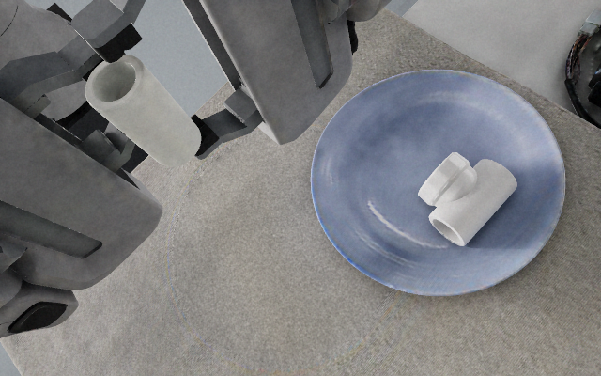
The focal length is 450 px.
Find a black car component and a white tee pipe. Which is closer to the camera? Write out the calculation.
Black car component: pixel (589, 28), depth ≈ 46.5 cm
White tee pipe: pixel (120, 92), depth ≈ 21.6 cm
Compare the depths: 21.6 < 46.5
Closer: white tee pipe
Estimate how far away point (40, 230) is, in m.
0.247
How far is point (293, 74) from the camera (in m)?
0.262
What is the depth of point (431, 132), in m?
0.412
